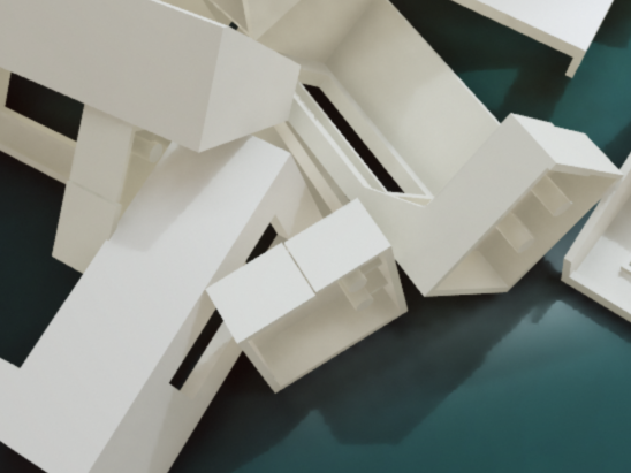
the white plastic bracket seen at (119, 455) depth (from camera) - 27 centimeters
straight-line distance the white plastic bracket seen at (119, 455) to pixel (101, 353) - 3 centimeters
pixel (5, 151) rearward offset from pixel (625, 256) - 5 centimeters
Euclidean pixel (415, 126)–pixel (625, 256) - 8 centimeters
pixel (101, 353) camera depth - 27 centimeters
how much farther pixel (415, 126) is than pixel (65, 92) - 5 centimeters
